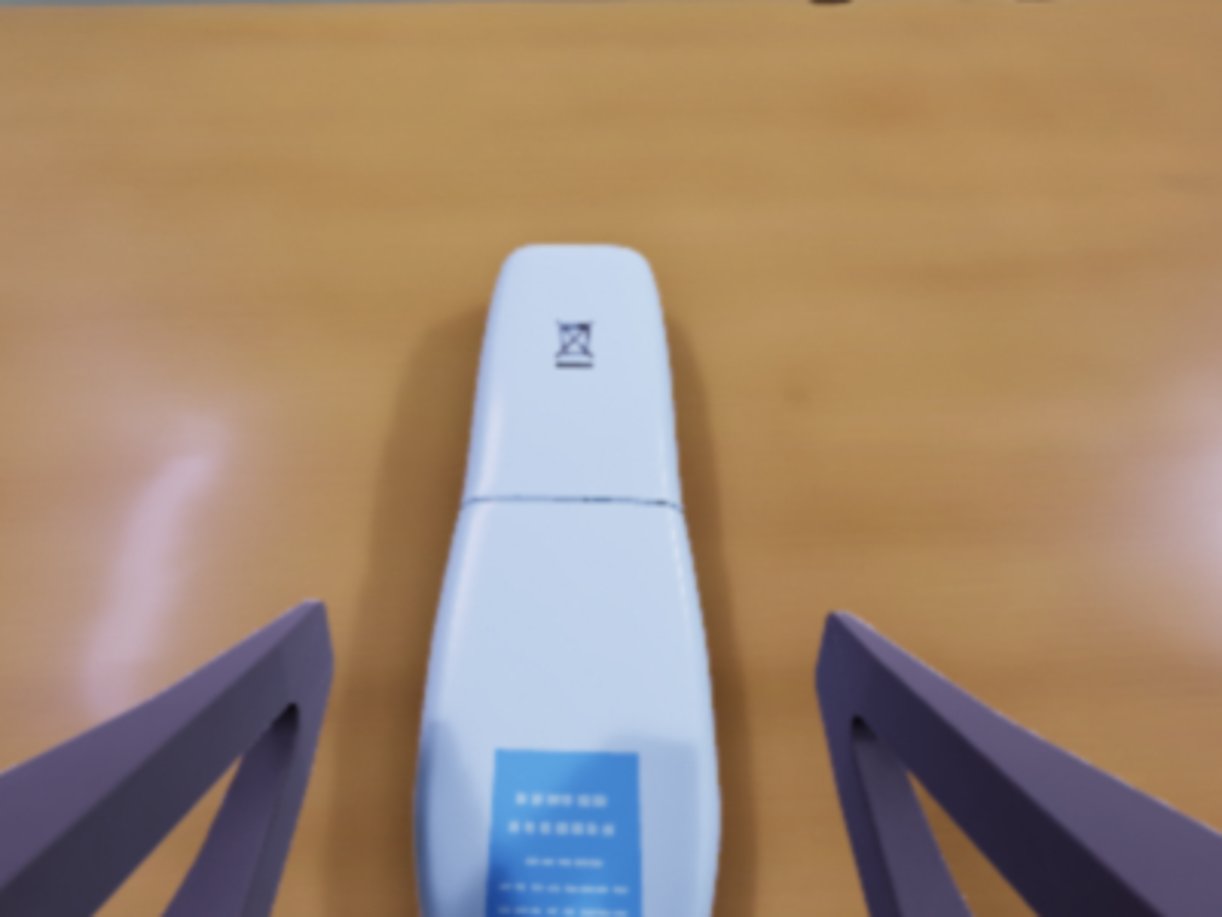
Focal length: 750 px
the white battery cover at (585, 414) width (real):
1.6 in
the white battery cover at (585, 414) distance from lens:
6.1 in
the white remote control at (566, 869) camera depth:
4.6 in
